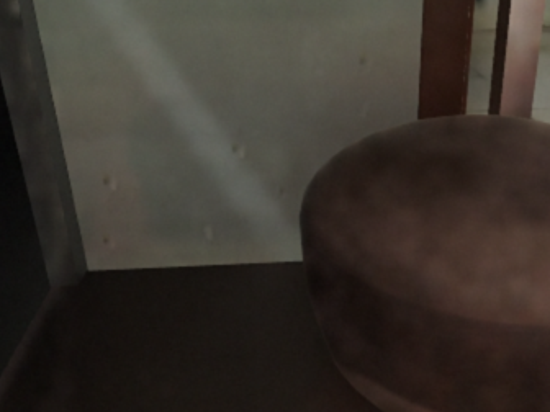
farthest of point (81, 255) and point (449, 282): Point (81, 255).
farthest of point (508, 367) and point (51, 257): Point (51, 257).
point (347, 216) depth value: 31 centimeters.
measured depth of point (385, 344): 31 centimeters.
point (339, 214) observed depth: 31 centimeters.
